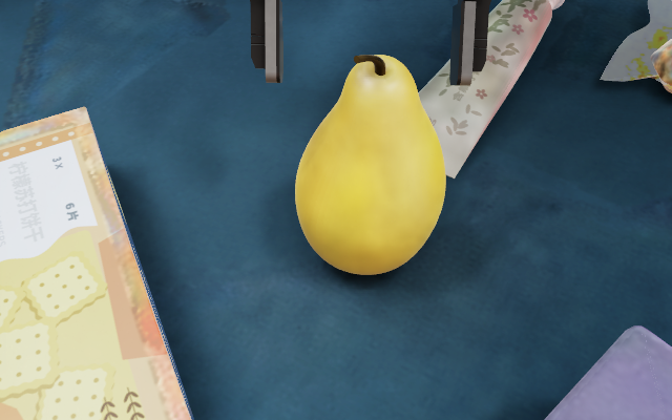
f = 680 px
The depth of the yellow pear-shaped toy at [395, 195] is 11.9 in.
The depth of point [390, 187] is 11.8 in.
The depth of point [623, 264] is 14.0 in.
The depth of point [634, 218] is 14.7 in.
The depth of point [445, 362] is 12.6 in.
The depth of point [326, 159] is 12.2 in.
The depth of point [336, 78] exceeds that of point [501, 307] by 4.1 in.
Taking depth into account, the yellow pear-shaped toy at [395, 195] and point [336, 78] are 6.4 in apart.
